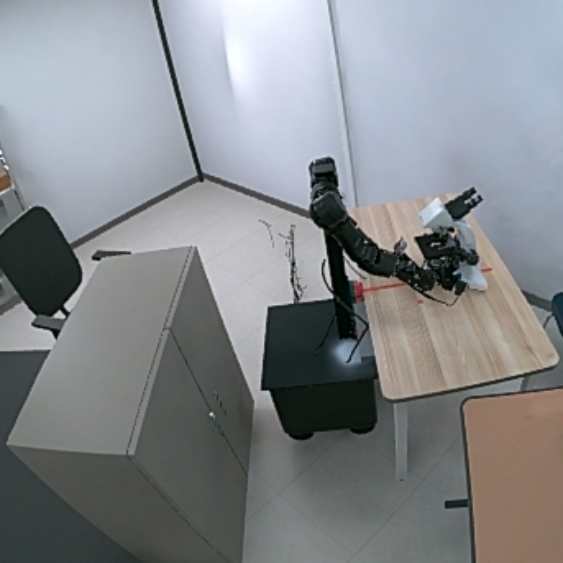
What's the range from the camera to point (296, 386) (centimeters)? I'd say 176 cm.
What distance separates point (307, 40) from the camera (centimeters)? Somewhere near 262 cm.
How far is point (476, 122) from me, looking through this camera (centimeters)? 209 cm from the camera.
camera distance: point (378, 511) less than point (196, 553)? No.
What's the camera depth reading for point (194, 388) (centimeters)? 149 cm or so.
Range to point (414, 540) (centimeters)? Roughly 160 cm from the viewpoint.
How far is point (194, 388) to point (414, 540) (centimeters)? They're about 108 cm apart.
